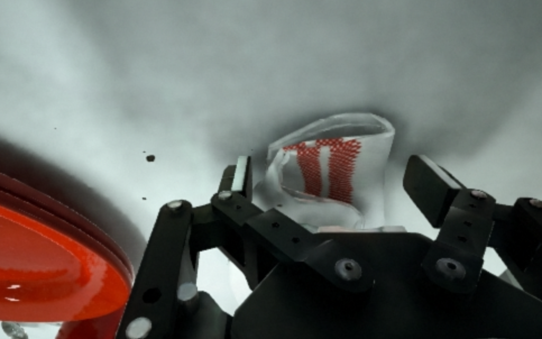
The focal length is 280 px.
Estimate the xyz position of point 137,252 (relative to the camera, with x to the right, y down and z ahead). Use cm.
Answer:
(-11.8, 7.3, 24.8)

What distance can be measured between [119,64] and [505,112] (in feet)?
0.604

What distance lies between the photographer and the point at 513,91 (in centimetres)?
13.2

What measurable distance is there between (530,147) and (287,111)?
0.140m

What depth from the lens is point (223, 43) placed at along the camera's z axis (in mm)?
116

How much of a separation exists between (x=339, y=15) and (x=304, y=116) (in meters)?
0.047

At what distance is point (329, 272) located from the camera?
6.9cm

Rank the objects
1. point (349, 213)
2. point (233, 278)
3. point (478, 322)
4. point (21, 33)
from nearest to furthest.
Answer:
1. point (478, 322)
2. point (21, 33)
3. point (349, 213)
4. point (233, 278)

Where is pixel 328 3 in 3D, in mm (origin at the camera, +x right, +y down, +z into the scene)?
(21, -61, 106)

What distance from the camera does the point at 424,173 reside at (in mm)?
137

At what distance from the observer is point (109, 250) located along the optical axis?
0.186 metres

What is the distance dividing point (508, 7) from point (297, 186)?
0.115 metres

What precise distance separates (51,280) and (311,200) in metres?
0.279

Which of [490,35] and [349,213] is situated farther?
[349,213]

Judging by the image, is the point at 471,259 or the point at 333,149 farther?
the point at 333,149

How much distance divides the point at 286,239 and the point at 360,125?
0.077 m

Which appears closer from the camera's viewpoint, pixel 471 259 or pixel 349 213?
pixel 471 259

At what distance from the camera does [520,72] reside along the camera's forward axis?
125 millimetres

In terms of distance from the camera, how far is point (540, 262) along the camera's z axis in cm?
9.5

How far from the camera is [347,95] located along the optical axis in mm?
134

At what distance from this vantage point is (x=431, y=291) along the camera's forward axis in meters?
0.068

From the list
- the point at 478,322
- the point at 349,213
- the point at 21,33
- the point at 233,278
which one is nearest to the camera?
the point at 478,322

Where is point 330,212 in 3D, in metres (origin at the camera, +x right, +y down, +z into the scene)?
(0.032, 0.023, 0.150)
